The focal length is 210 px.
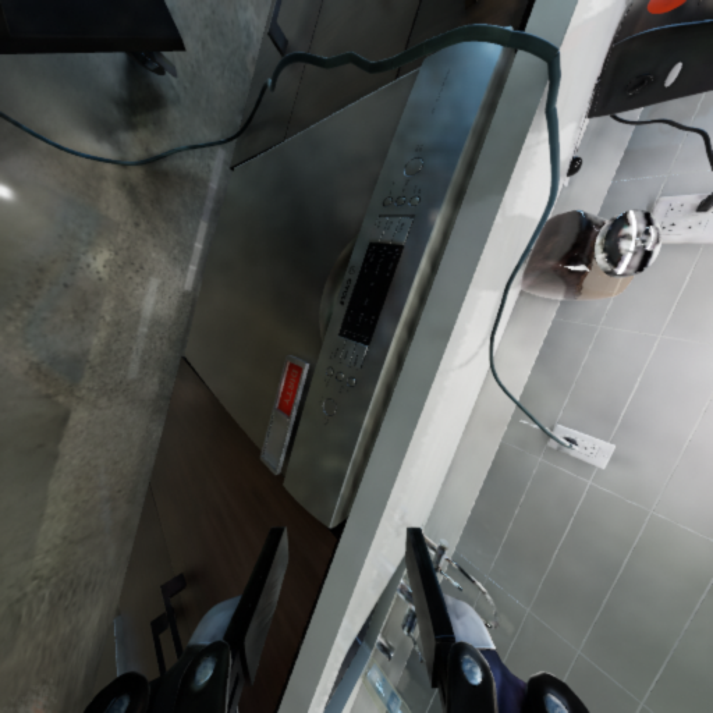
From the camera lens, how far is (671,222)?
0.516 m

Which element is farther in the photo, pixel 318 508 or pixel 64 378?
pixel 64 378

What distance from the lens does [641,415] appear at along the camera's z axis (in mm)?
516

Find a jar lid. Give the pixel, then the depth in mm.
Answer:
(623, 248), 414 mm

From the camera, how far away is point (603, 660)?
0.507 metres

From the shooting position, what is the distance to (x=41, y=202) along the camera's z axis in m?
0.475

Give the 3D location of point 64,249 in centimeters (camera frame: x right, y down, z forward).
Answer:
(-71.6, -26.2, 51.6)

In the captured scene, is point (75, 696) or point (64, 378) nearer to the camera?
point (64, 378)

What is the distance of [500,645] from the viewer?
2.019 ft

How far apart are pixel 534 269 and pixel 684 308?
36.3 cm

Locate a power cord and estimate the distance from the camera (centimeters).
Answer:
(309,57), 27.1 centimeters

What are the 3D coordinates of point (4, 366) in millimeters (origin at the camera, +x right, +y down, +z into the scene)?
(-844, 25, 505)

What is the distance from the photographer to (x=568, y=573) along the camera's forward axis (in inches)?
21.85

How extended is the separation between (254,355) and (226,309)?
19.5 cm

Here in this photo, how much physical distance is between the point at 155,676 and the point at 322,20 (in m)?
1.635

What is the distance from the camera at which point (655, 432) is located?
0.502 meters

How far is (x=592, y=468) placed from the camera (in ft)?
1.810

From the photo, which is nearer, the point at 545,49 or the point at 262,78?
the point at 545,49

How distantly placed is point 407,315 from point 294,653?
48.7cm
